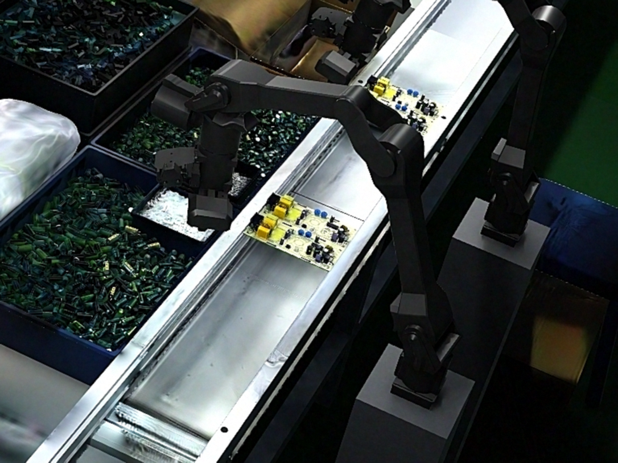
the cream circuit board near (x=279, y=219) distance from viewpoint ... 2.19m
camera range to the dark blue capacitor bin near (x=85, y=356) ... 1.90m
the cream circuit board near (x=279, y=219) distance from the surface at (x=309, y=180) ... 0.22m
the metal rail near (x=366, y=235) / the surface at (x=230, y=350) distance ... 0.32m
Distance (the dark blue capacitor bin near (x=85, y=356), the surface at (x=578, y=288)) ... 1.38m
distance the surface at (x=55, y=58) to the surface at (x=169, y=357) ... 0.59m
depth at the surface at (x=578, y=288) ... 2.96m
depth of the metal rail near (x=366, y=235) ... 2.20m
